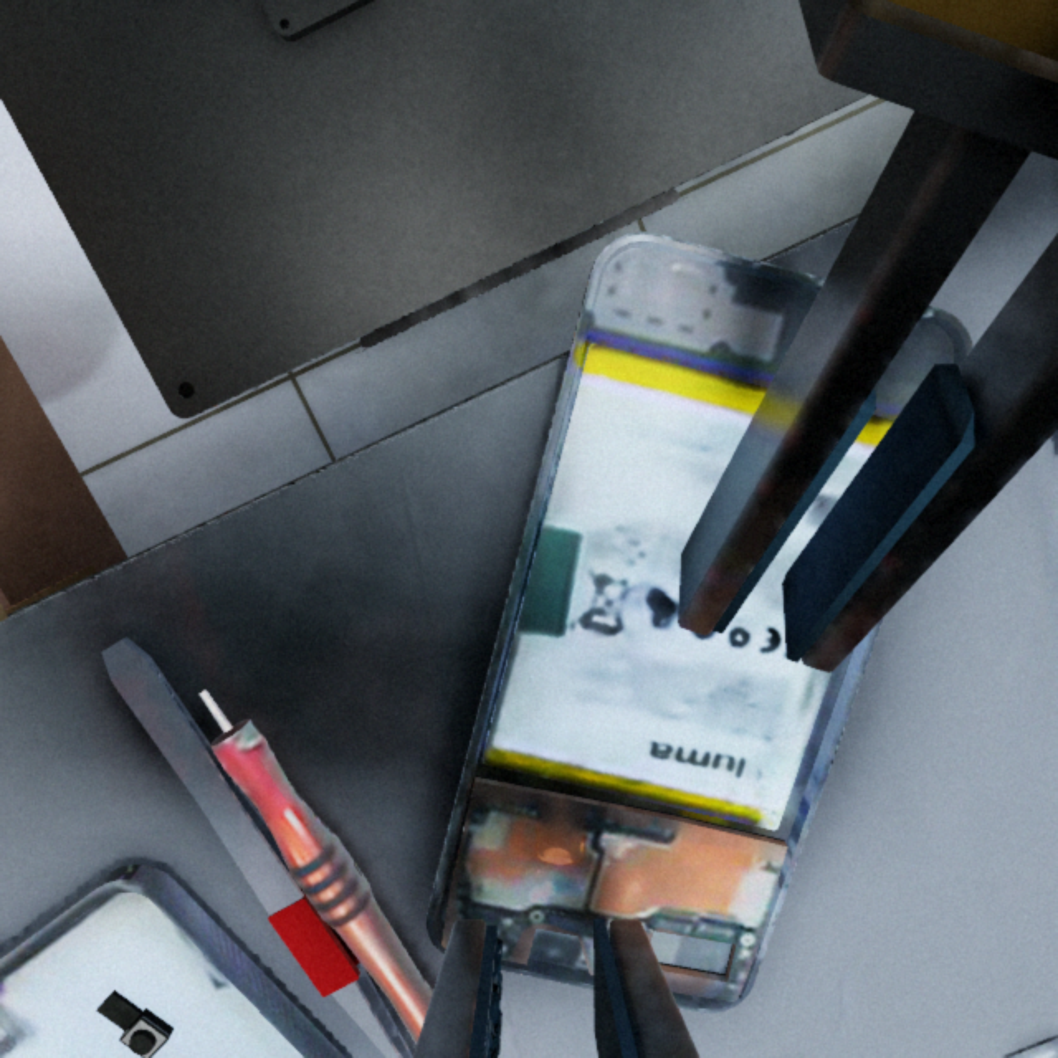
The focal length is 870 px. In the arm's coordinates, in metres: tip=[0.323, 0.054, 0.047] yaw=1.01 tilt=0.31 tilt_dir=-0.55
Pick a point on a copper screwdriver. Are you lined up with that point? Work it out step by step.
Copper screwdriver: pixel (349, 888)
Spot straight below the gripper: (545, 894)
Error right in the picture ~ -0.041 m
Error up in the picture ~ 0.003 m
Picture right, in the arm's axes = (cos(yaw), sin(yaw)) = (cos(1.01), sin(1.01)) = (0.532, 0.847)
Picture up, in the arm's axes = (-sin(yaw), cos(yaw)) = (-0.847, 0.532)
Move = error right * picture right + error up * picture up = -0.041 * (0.532, 0.847) + 0.003 * (-0.847, 0.532) = (-0.024, -0.033) m
Goal = tip + move = (0.323, 0.054) + (-0.024, -0.033) = (0.299, 0.021) m
Length of the move = sqrt((-0.024)**2 + (-0.033)**2) = 0.041 m
Lined up (within 0.02 m)? 0.041 >= 0.02, so no
